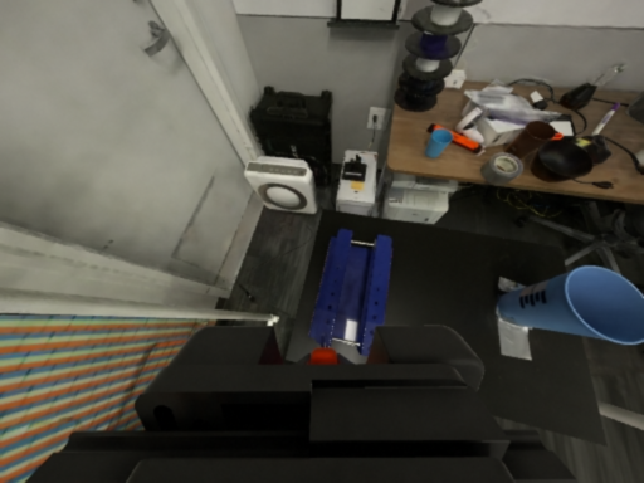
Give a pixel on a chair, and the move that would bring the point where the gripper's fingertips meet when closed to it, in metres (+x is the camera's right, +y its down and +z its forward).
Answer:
[637, 213], offset (1.438, -0.216, 0.749)

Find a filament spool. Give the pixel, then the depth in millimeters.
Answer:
(406, 82), 882 millimeters

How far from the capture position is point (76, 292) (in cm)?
56.9

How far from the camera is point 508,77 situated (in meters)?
0.95

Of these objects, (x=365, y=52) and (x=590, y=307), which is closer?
(x=590, y=307)

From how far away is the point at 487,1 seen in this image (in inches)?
30.13

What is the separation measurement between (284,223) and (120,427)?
1258 millimetres

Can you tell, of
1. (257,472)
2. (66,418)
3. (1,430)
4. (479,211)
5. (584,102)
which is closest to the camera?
(257,472)

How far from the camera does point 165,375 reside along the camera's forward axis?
3.6 centimetres

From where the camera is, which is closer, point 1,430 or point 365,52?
point 1,430

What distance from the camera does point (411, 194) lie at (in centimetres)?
134.5

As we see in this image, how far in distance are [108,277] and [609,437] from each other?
92.90 inches

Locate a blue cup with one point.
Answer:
(544, 302)

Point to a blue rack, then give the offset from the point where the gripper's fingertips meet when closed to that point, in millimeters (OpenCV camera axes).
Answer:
[355, 303], offset (64, 34, 235)

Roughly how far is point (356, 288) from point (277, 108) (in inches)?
45.99

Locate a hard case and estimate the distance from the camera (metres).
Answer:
(274, 115), 1.159 metres

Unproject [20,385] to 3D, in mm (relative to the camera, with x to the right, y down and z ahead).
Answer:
(-719, 344, 467)

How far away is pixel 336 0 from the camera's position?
84.9cm

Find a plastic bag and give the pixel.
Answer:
[513, 108]

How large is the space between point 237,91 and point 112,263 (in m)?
1.02

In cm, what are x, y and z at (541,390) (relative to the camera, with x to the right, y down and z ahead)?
(35.4, 24.1, 31.6)

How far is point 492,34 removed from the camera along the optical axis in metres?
0.84

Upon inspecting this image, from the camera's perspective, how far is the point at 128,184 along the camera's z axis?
2.492 feet
